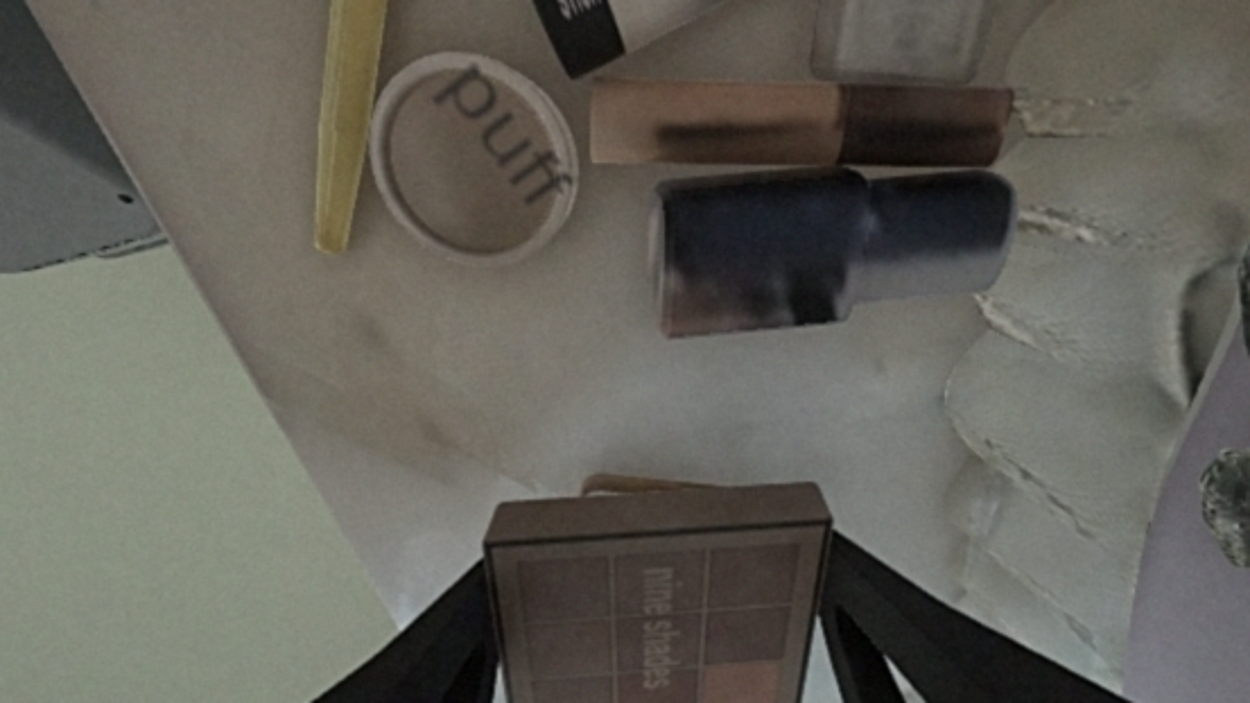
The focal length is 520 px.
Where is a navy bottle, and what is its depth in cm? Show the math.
Pixel: (733, 252)
Edges: (649, 261), (862, 242)
Size in pixels = √((862 - 649)² + (261 - 242)²) = 214 px
Physical size ≈ 5.4 cm
Distance from the camera = focal length × physical size / size in pixels = 520 × 5.4 / 214 = 13.1 cm
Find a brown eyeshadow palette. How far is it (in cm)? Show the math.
Pixel: (577, 640)
Edges: (493, 623), (820, 601)
Size in pixels = √((820 - 493)² + (623 - 601)²) = 328 px
Physical size ≈ 6.3 cm
Distance from the camera = focal length × physical size / size in pixels = 520 × 6.3 / 328 = 10.0 cm
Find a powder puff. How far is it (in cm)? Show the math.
Pixel: (487, 159)
Edges: (404, 225), (540, 90)
Size in pixels = √((540 - 404)² + (225 - 90)²) = 192 px
Physical size ≈ 4.7 cm
Distance from the camera = focal length × physical size / size in pixels = 520 × 4.7 / 192 = 12.7 cm
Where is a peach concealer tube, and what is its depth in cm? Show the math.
Pixel: (649, 129)
Edges: (590, 119), (845, 125)
Size in pixels = √((845 - 590)² + (125 - 119)²) = 255 px
Physical size ≈ 6.1 cm
Distance from the camera = focal length × physical size / size in pixels = 520 × 6.1 / 255 = 12.4 cm
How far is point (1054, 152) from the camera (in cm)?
13.4
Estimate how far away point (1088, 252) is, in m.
0.131
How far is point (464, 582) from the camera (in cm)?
9.3
